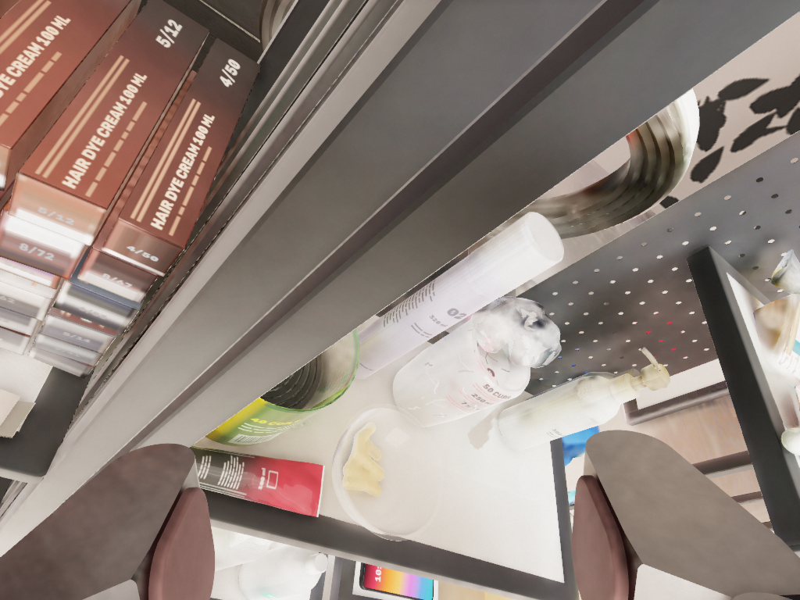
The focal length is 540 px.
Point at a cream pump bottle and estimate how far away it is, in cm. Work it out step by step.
Pixel: (594, 392)
Opposite edges: (565, 384), (580, 431)
Size in pixels = sqrt((580 - 565)^2 + (431 - 384)^2) = 49 px
Actual size ≈ 5.8 cm
Depth = focal length * actual size / size in pixels = 540 * 5.8 / 49 = 63.9 cm
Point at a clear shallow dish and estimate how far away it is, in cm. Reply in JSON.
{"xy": [408, 483], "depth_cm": 57.1}
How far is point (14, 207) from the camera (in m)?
0.274
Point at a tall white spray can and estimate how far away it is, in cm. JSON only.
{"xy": [492, 270], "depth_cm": 44.9}
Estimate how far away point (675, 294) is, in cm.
63.5
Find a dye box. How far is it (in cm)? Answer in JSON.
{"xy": [53, 184], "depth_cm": 26.2}
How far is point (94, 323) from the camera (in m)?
0.352
